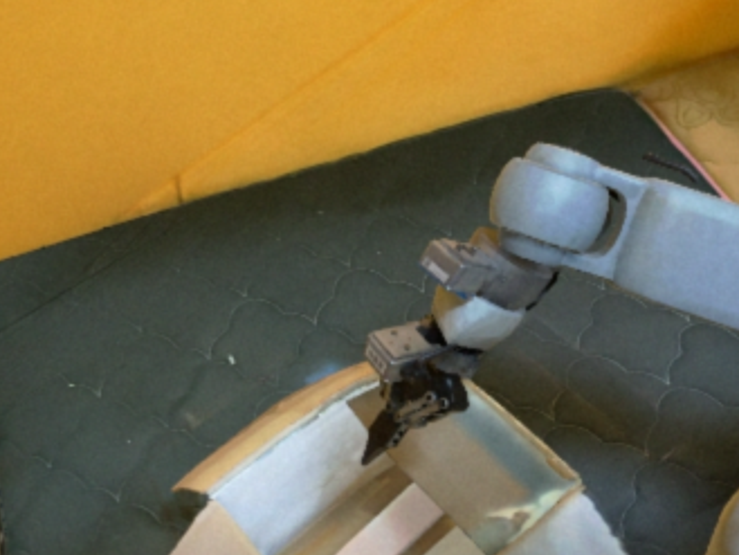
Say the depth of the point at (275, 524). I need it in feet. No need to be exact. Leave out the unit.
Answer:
4
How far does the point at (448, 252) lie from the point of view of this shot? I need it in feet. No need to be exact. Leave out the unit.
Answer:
3
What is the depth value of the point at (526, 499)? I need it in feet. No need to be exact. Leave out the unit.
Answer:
4
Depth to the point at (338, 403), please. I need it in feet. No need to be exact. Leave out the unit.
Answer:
4
